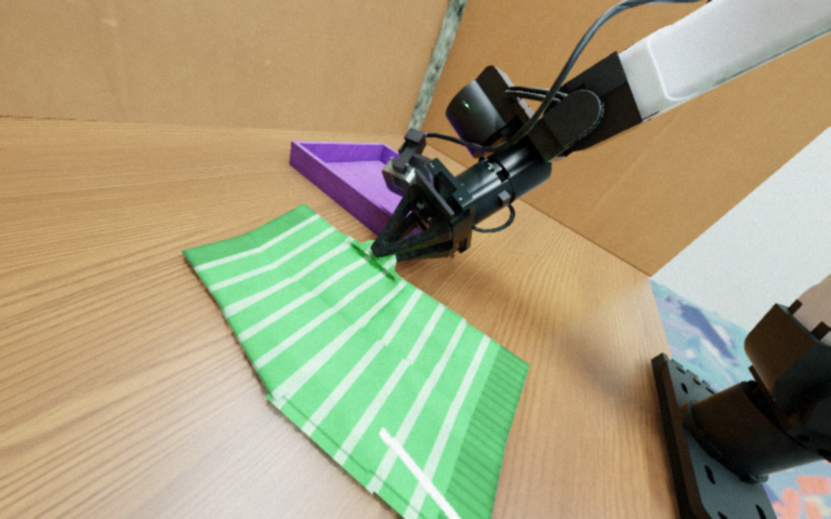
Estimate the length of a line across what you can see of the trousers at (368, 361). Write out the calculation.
Actual size ≈ 30.4 cm
Endpoints: (220, 240), (500, 469)
Apparent size = √((500 - 220)² + (469 - 240)²) = 362 px
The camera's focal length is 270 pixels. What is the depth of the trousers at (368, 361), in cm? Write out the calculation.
Distance = focal length × actual size / apparent size = 270 × 30.4 / 362 = 22.7 cm
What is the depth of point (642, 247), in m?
0.67
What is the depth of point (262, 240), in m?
0.28
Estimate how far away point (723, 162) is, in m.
0.55
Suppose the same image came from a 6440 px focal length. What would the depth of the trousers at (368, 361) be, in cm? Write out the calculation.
Distance = focal length × actual size / apparent size = 6440 × 30.4 / 362 = 540.8 cm
